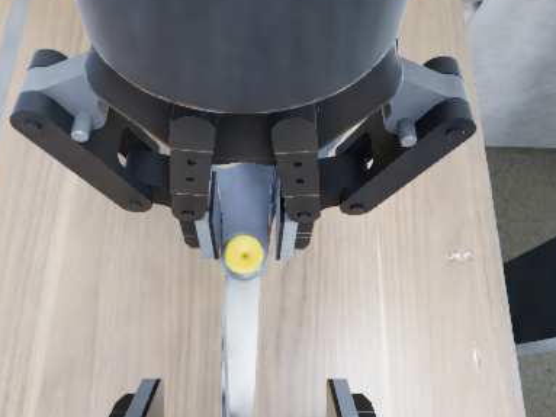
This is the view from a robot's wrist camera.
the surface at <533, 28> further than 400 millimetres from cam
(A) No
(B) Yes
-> B
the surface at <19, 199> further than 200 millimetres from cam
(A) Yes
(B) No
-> A
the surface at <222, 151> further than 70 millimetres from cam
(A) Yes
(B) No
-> A
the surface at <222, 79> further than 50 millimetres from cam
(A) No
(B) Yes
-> B
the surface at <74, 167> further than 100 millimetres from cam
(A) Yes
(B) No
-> A
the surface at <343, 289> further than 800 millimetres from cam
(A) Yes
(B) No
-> B
